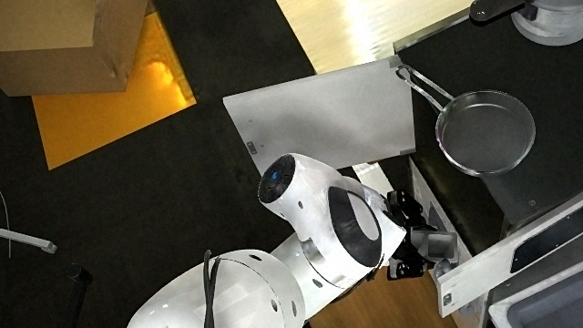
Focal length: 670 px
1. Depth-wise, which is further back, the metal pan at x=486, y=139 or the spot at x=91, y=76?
The spot at x=91, y=76
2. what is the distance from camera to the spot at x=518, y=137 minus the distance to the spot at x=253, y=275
293 millimeters
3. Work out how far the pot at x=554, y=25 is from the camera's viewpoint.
869 millimeters
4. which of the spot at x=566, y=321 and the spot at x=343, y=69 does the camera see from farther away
The spot at x=566, y=321
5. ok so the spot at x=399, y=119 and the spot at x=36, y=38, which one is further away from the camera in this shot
The spot at x=36, y=38
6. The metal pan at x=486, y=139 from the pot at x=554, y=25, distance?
174 millimeters
